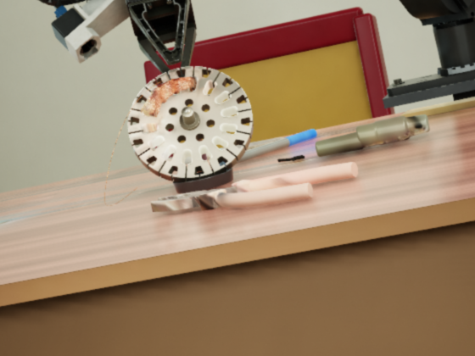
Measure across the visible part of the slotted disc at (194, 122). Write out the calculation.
True size ≈ 12.8 cm
Endpoints: (128, 135), (251, 111)
Size in pixels = √((251 - 128)² + (135 - 111)²) = 125 px
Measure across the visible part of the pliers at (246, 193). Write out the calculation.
True size ≈ 20.1 cm
Endpoints: (151, 209), (357, 175)
Size in pixels = √((357 - 151)² + (209 - 175)²) = 209 px
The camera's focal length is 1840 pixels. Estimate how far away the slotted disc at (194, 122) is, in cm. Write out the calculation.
Distance = focal length × true size / size in pixels = 1840 × 12.8 / 125 = 188.4 cm
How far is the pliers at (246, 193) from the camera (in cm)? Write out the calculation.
Distance = focal length × true size / size in pixels = 1840 × 20.1 / 209 = 177.0 cm
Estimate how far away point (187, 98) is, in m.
1.882
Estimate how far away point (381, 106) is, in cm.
272.4
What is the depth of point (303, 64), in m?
2.781
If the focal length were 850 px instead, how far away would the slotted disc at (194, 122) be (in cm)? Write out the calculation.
Distance = focal length × true size / size in pixels = 850 × 12.8 / 125 = 87.0 cm
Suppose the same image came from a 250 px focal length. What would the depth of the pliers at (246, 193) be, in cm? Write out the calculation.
Distance = focal length × true size / size in pixels = 250 × 20.1 / 209 = 24.0 cm
